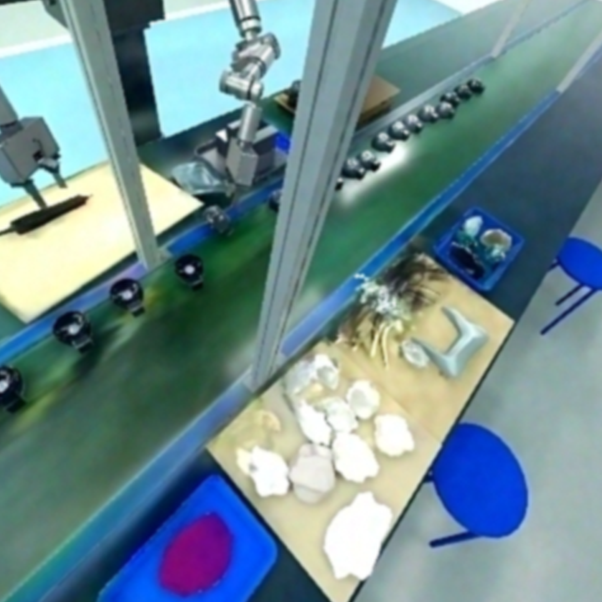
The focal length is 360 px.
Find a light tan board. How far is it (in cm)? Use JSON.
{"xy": [296, 533], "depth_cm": 71.2}
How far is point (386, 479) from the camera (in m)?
0.792
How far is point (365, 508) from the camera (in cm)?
72.7
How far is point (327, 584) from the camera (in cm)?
67.6
